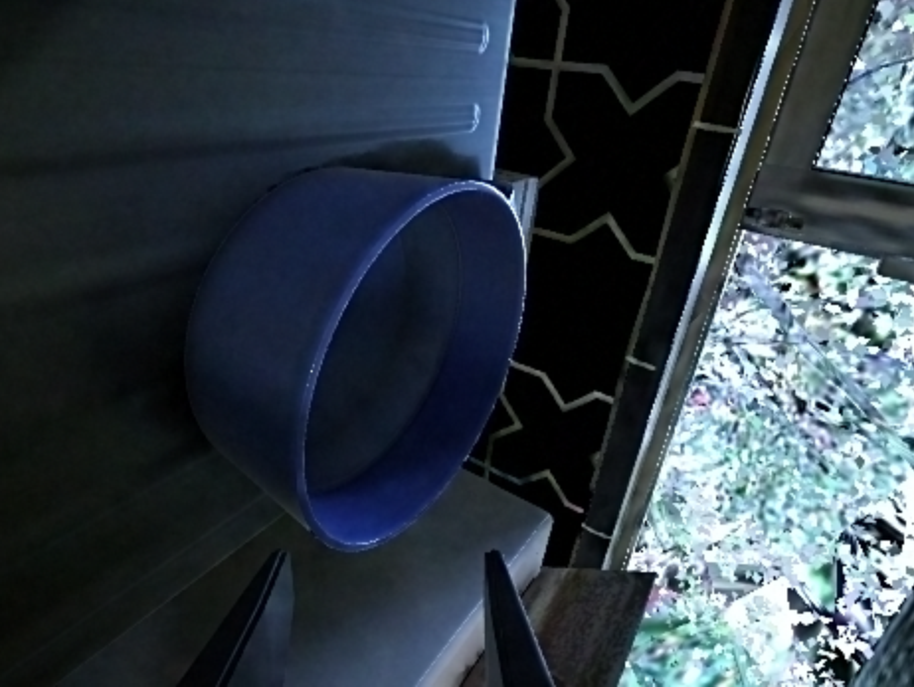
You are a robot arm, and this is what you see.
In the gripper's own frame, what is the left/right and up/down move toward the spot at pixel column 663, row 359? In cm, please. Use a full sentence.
To line the gripper up with the spot at pixel column 663, row 359 in its own frame, it should move 15.6 cm right and 5.7 cm down.
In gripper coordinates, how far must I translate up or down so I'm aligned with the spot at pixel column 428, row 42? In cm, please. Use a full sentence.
For the arm to point straight at the spot at pixel column 428, row 42, its up/down shift in gripper coordinates is 11.0 cm up.
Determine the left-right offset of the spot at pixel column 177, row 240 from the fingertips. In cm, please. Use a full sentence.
Compared with the fingertips, the spot at pixel column 177, row 240 sits off to the side by 5.4 cm left.
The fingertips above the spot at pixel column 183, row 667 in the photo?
Yes.
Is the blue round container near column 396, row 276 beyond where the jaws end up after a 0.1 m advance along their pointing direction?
no
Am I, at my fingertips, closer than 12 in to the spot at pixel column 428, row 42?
yes
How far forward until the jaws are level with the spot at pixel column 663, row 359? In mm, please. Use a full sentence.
The forward distance from the fingertips along the approach axis to the spot at pixel column 663, row 359 is 270 mm.
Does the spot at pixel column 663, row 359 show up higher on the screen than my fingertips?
Yes.
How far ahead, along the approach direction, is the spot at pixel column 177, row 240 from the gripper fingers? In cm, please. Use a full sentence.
Along the tool axis, the spot at pixel column 177, row 240 sits beyond the tool tip by 5.0 cm.
